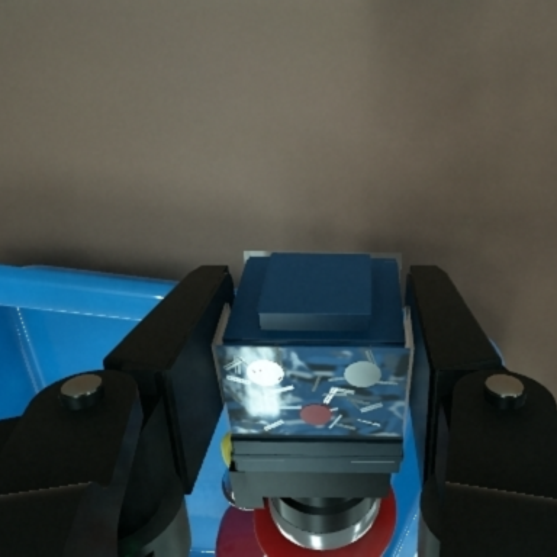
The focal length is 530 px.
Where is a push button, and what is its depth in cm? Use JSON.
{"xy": [327, 382], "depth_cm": 9.5}
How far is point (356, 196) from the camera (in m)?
0.226
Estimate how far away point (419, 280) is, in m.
0.098
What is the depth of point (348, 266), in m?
0.104
